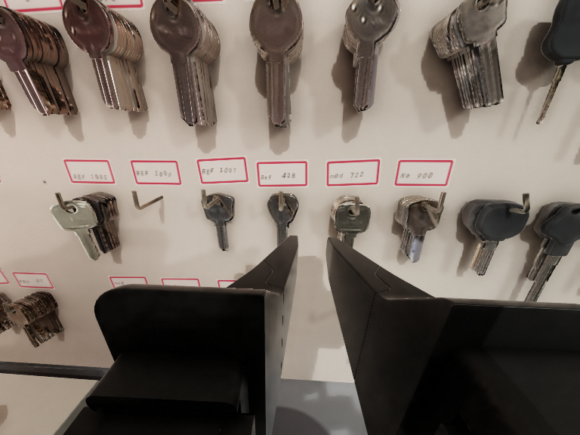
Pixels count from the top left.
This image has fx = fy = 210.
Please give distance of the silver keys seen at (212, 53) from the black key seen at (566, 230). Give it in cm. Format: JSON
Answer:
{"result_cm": 24.0}
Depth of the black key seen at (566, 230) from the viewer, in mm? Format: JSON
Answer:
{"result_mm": 135}
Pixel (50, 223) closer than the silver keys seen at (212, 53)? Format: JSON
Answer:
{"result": false}
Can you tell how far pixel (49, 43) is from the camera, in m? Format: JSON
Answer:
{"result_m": 0.118}
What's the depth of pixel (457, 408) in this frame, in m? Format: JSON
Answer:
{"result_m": 0.036}
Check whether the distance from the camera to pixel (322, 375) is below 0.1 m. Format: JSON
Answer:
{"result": false}
